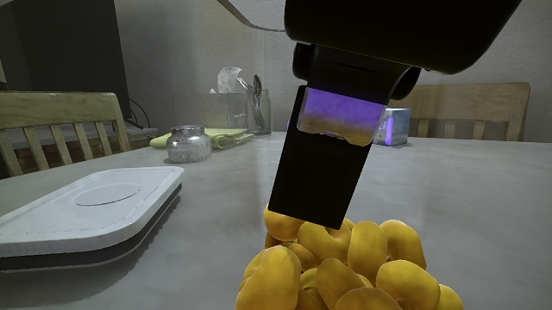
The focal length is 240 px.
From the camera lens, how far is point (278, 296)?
7.9 cm

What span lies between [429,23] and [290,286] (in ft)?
0.27

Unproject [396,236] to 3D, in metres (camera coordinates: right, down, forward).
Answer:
(0.060, 0.040, 0.120)

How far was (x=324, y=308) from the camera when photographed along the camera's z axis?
9.1 centimetres

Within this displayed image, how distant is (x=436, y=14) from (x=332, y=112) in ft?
0.07

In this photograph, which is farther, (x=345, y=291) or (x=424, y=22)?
(x=345, y=291)

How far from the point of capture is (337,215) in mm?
68

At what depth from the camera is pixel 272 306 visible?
0.08m

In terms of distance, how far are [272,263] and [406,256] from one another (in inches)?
2.80

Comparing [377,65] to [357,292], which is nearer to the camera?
[377,65]

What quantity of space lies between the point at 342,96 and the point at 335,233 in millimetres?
100

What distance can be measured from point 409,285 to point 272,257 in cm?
5.2

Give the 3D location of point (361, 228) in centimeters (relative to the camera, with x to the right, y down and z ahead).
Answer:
(4.1, 3.5, 11.6)

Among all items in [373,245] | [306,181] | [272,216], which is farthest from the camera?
[272,216]

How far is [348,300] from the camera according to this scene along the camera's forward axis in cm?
7.2

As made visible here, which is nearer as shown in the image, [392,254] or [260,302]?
[260,302]

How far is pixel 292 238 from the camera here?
0.13 metres

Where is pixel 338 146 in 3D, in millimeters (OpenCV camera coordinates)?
(16, -2, 63)

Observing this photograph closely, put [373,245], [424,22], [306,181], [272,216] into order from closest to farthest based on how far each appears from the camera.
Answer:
[424,22] → [306,181] → [373,245] → [272,216]

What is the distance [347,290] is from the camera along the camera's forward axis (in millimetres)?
84

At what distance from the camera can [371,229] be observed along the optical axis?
4.52 inches

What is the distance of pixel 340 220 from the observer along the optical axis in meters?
0.07

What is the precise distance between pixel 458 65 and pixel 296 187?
0.04 meters
